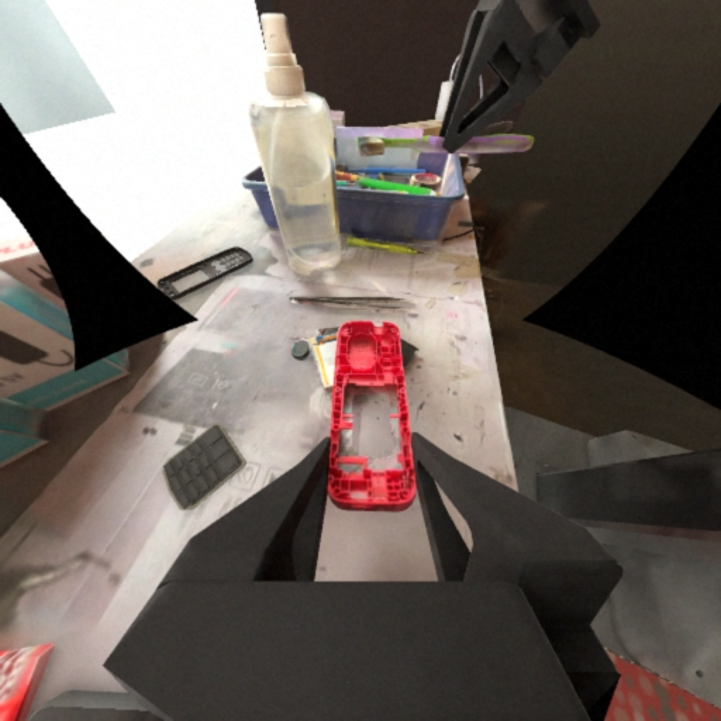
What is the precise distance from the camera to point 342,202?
0.914 feet

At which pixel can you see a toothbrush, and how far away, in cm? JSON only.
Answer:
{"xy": [369, 142], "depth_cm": 22.9}

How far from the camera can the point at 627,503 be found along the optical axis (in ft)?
1.298

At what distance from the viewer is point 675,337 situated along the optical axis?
1.3 cm

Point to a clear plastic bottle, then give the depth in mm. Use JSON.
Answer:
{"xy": [304, 200], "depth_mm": 211}

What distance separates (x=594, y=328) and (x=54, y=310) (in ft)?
0.919

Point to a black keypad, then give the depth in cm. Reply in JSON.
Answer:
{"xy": [218, 458], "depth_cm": 15.3}

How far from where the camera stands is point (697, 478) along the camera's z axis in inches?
12.66

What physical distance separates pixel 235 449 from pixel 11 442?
150mm

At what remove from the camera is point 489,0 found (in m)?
0.176

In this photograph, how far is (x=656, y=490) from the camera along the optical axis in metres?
0.362

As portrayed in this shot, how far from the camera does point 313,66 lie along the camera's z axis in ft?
1.558

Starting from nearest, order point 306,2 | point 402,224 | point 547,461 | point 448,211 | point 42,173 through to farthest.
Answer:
point 42,173 → point 448,211 → point 402,224 → point 306,2 → point 547,461

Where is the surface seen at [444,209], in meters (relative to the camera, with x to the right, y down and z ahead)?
(0.103, -0.186, 0.262)

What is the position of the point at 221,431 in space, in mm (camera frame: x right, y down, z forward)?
(-107, 55, 164)

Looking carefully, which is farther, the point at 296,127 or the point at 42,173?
the point at 296,127

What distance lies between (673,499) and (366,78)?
3.278 feet

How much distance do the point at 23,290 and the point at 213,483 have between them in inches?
7.09

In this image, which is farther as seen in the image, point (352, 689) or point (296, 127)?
point (296, 127)

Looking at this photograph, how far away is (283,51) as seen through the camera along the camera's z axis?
0.162 metres

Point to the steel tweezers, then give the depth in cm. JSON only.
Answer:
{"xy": [333, 302], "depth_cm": 23.6}
